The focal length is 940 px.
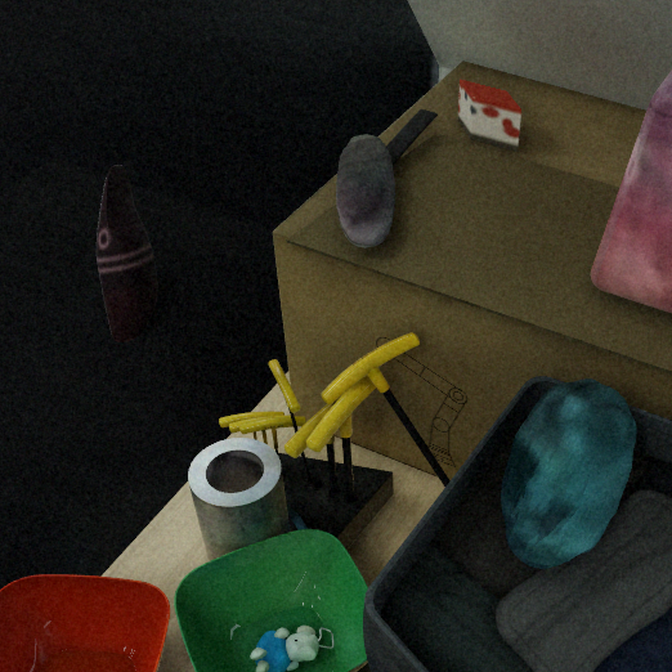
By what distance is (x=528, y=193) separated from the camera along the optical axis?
116.9 centimetres

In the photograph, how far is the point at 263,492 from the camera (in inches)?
41.04

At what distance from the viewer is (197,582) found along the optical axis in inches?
41.80

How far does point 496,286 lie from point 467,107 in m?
0.34

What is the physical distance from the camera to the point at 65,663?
3.503 ft

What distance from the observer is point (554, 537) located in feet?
2.60

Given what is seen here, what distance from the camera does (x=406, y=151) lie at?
126.1cm

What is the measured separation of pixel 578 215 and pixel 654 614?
0.53 meters

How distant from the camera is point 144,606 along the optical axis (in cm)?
106.0

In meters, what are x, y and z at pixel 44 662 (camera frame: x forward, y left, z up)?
(1.071, 0.316, -0.362)

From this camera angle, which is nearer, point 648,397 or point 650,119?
point 650,119

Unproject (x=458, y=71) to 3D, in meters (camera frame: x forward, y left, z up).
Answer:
(1.431, -0.191, 0.396)

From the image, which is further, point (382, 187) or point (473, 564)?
point (382, 187)

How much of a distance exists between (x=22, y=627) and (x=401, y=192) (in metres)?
0.66

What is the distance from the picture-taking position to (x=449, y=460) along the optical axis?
120.9cm

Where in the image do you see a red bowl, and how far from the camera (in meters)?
[23, 663], 1.057 meters

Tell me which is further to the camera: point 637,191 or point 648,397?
point 648,397

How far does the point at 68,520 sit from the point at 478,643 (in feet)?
5.75
